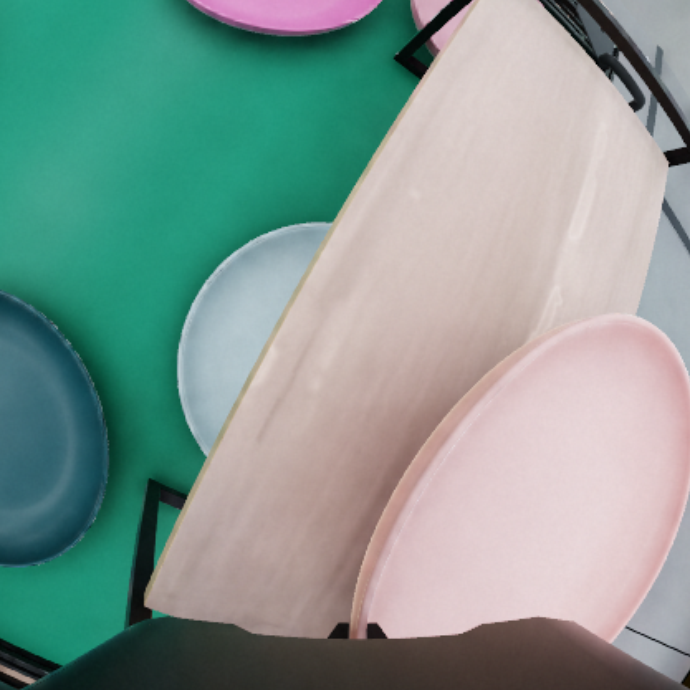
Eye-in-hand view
> How far away from the viewer does the point at x=154, y=83 sit (cm)? Return JSON.
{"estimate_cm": 25.4}
> Estimate how far from the lens the point at x=196, y=230 is. Use cm. Return JSON.
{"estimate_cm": 27.9}
> Check whether the distance from the camera to the point at x=138, y=416 exceeds 10 centimeters. Return JSON.
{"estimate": true}
> distance from camera to the point at x=285, y=249 (cm)? Return JSON.
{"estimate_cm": 28.8}
> distance camera the point at x=373, y=295
Use cm. Return JSON.
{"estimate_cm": 16.9}
> Distance, the point at x=196, y=230 to the point at x=459, y=475 (cm)? Return JSON.
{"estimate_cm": 23.3}
> Of the point at x=459, y=475 and the point at x=98, y=290, which one is farther from the camera? Return JSON.
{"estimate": "point at x=98, y=290"}
